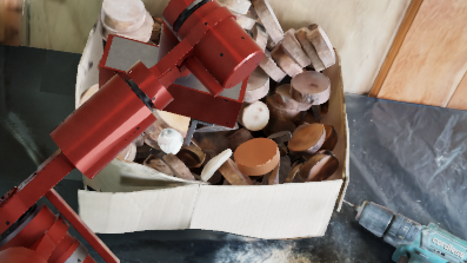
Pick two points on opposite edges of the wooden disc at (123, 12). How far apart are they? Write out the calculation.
Real span ≈ 6.0 cm
Edges: (101, 12), (144, 12)
Apparent span = 144 − 101 = 43 px
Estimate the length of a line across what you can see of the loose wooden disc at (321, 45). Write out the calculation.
Real span ≈ 5.5 cm
Edges: (313, 30), (333, 64)
Apparent span = √((333 − 313)² + (64 − 30)²) = 39 px
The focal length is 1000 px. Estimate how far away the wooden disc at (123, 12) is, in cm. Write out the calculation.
Distance = focal length × real span ÷ apparent span = 1000 × 6.0 ÷ 43 = 139.5 cm
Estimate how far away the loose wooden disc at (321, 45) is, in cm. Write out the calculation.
Distance = focal length × real span ÷ apparent span = 1000 × 5.5 ÷ 39 = 141.0 cm
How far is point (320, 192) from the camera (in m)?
1.342
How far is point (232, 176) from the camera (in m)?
1.362
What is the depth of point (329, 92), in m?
1.415
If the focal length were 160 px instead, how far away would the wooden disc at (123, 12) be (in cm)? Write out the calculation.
Distance = focal length × real span ÷ apparent span = 160 × 6.0 ÷ 43 = 22.3 cm
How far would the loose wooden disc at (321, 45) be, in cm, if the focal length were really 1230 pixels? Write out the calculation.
Distance = focal length × real span ÷ apparent span = 1230 × 5.5 ÷ 39 = 173.5 cm
